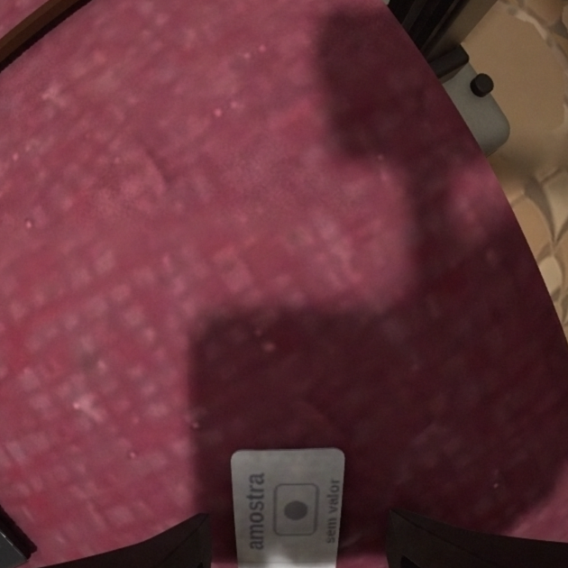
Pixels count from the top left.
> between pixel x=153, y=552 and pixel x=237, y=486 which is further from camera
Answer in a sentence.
Pixel x=237, y=486 is further.
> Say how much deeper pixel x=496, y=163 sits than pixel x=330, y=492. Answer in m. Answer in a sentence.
Pixel x=496, y=163 is farther by 0.798 m.
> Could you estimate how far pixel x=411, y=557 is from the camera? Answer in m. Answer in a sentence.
Pixel x=411, y=557 sits about 0.082 m away.
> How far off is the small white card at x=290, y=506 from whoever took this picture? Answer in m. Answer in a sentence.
I'd say 0.107 m.
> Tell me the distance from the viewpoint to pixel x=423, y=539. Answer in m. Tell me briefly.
About 0.077 m.
